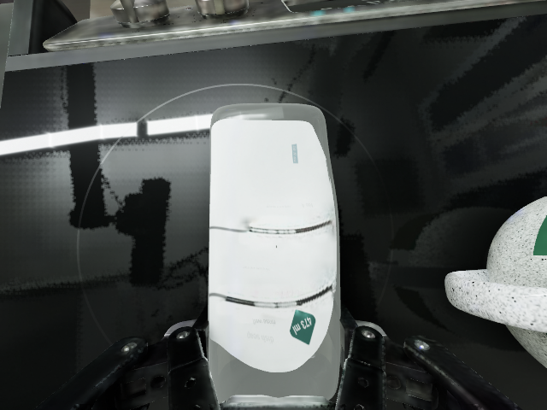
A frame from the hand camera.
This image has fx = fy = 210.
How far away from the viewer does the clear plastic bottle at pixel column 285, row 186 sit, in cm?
Close to 11.1 cm.
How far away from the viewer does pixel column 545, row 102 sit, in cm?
Close to 17.7 cm.
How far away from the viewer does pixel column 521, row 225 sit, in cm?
Close to 12.2 cm.
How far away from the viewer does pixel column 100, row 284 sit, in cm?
Close to 15.0 cm.
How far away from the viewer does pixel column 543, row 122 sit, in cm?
Close to 17.4 cm.
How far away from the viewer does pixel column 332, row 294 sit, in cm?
Close to 10.3 cm.
